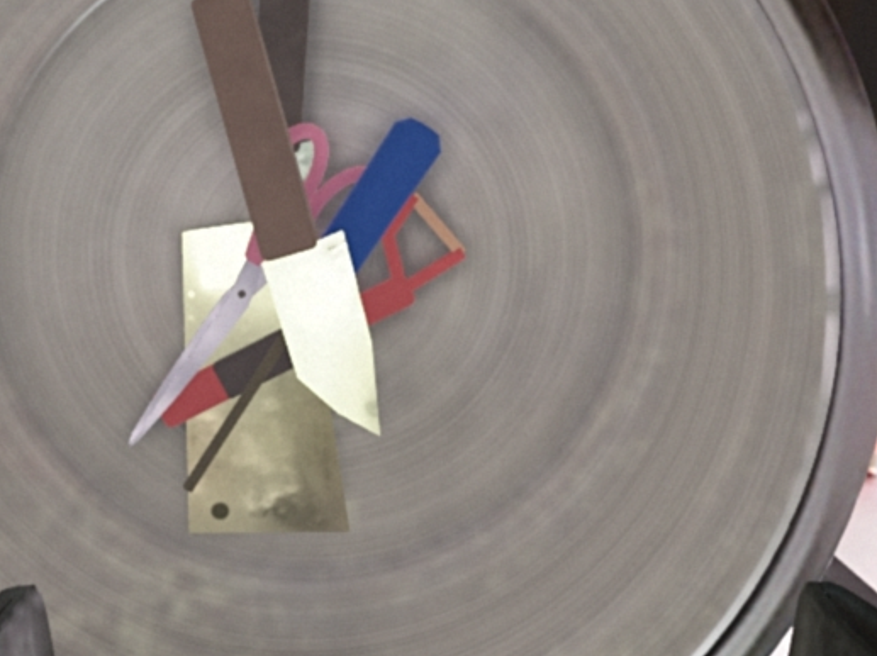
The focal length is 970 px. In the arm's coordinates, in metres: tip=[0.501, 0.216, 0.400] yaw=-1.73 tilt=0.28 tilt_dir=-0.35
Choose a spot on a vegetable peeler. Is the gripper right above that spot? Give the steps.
Vegetable peeler: pixel (404, 289)
Spot straight below the gripper: (366, 240)
Offset right in the image ≈ 0.020 m
Offset up in the image ≈ -0.027 m
Image right, in the arm's axes = (cos(yaw), sin(yaw)) = (cos(-1.73), sin(-1.73)) = (-0.159, -0.987)
Image up, in the arm's axes = (-sin(yaw), cos(yaw)) = (0.987, -0.159)
Move = offset right · image right + offset up · image up = 0.020 · (-0.159, -0.987) + (-0.027) · (0.987, -0.159) = (-0.030, -0.015) m
Goal = tip + move = (0.501, 0.216) + (-0.030, -0.015) = (0.471, 0.201) m
Distance to move = √((-0.030)² + (-0.015)²) = 0.034 m
Lined up (within 0.02 m)? 0.034 ≥ 0.02, so no
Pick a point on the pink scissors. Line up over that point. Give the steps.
Pink scissors: pixel (224, 314)
Spot straight below the gripper: (366, 240)
Offset right in the image ≈ -0.072 m
Offset up in the image ≈ -0.038 m
Image right, in the arm's axes = (cos(yaw), sin(yaw)) = (cos(-1.73), sin(-1.73)) = (-0.159, -0.987)
Image up, in the arm's axes = (-sin(yaw), cos(yaw)) = (0.987, -0.159)
Move = offset right · image right + offset up · image up = -0.072 · (-0.159, -0.987) + (-0.038) · (0.987, -0.159) = (-0.026, 0.077) m
Goal = tip + move = (0.501, 0.216) + (-0.026, 0.077) = (0.475, 0.293) m
Distance to move = √((-0.026)² + 0.077²) = 0.081 m
Lined up before moving (within 0.02 m)? 0.081 ≥ 0.02, so no
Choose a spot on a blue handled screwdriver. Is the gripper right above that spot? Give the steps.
Blue handled screwdriver: pixel (397, 150)
Spot straight below the gripper: (366, 240)
Offset right in the image ≈ 0.016 m
Offset up in the image ≈ 0.045 m
Image right, in the arm's axes = (cos(yaw), sin(yaw)) = (cos(-1.73), sin(-1.73)) = (-0.159, -0.987)
Image up, in the arm's axes = (-sin(yaw), cos(yaw)) = (0.987, -0.159)
Move = offset right · image right + offset up · image up = 0.016 · (-0.159, -0.987) + 0.045 · (0.987, -0.159) = (0.042, -0.023) m
Goal = tip + move = (0.501, 0.216) + (0.042, -0.023) = (0.543, 0.193) m
Distance to move = √(0.042² + (-0.023)²) = 0.048 m
Lined up (within 0.02 m)? 0.048 ≥ 0.02, so no
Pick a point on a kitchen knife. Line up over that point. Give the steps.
Kitchen knife: pixel (238, 48)
Spot straight below the gripper: (366, 240)
Offset right in the image ≈ -0.060 m
Offset up in the image ≈ 0.094 m
Image right, in the arm's axes = (cos(yaw), sin(yaw)) = (cos(-1.73), sin(-1.73)) = (-0.159, -0.987)
Image up, in the arm's axes = (-sin(yaw), cos(yaw)) = (0.987, -0.159)
Move = offset right · image right + offset up · image up = -0.060 · (-0.159, -0.987) + 0.094 · (0.987, -0.159) = (0.102, 0.044) m
Goal = tip + move = (0.501, 0.216) + (0.102, 0.044) = (0.603, 0.260) m
Distance to move = √(0.102² + 0.044²) = 0.111 m
Lined up before moving (within 0.02 m)? 0.111 ≥ 0.02, so no
